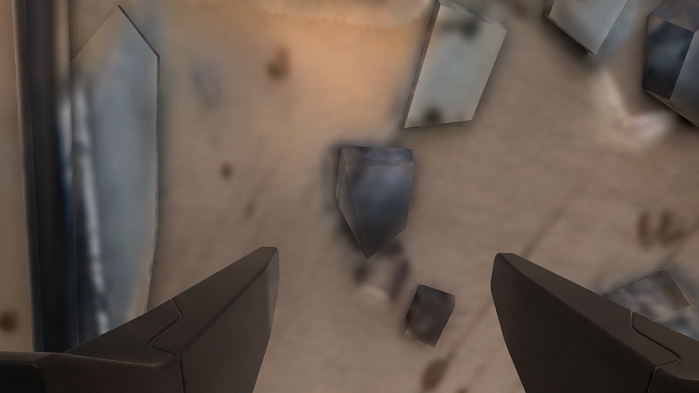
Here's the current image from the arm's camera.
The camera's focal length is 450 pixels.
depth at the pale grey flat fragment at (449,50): 6in
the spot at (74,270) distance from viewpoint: 7in
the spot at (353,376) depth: 8in
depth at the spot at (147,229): 7in
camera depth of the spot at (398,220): 6in
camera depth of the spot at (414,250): 7in
